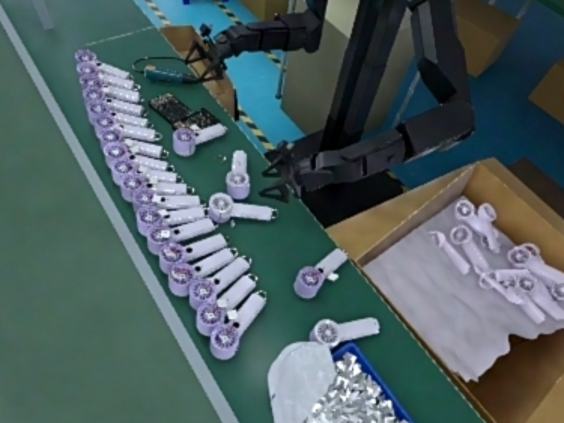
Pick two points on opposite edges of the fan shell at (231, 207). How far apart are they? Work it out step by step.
Real span ≈ 17.2 cm
Edges: (209, 207), (270, 207)
Span in pixels = 270 − 209 = 61 px
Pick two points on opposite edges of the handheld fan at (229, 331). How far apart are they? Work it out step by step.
Real span ≈ 17.8 cm
Edges: (215, 356), (253, 293)
Span in pixels = √((253 − 215)² + (356 − 293)²) = 74 px
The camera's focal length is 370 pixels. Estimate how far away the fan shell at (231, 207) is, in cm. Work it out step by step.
Depth = focal length × real span ÷ span in pixels = 370 × 17.2 ÷ 61 = 104.3 cm
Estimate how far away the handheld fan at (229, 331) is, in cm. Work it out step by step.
Depth = focal length × real span ÷ span in pixels = 370 × 17.8 ÷ 74 = 89.0 cm
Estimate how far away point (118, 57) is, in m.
1.357
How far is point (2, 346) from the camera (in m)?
0.823
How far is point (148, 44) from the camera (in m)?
1.417
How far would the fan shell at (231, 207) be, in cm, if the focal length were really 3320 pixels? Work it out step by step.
Depth = focal length × real span ÷ span in pixels = 3320 × 17.2 ÷ 61 = 936.1 cm
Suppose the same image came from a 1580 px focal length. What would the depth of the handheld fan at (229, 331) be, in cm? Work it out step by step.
Depth = focal length × real span ÷ span in pixels = 1580 × 17.8 ÷ 74 = 380.1 cm
